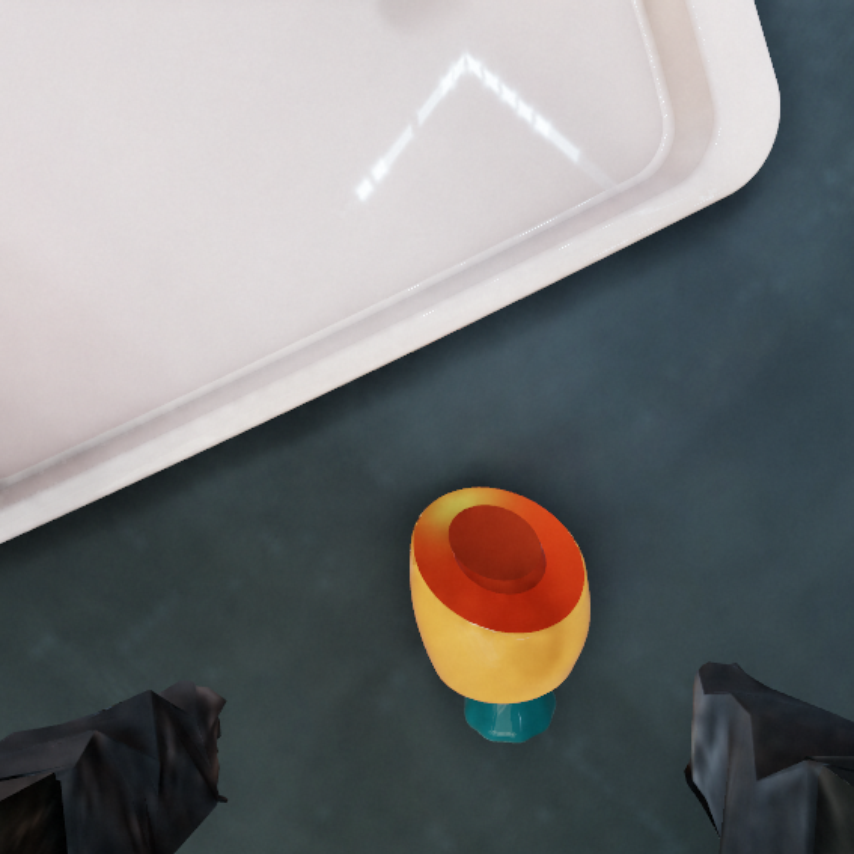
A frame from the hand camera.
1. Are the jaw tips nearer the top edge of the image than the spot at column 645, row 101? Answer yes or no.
No.
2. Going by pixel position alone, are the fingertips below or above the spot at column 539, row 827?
In the photo, the fingertips are above the spot at column 539, row 827.
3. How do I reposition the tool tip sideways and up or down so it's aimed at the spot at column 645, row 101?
3.8 cm to the right and 10.8 cm up to line up with the spot at column 645, row 101.
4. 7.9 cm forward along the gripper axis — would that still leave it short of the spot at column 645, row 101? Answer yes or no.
no
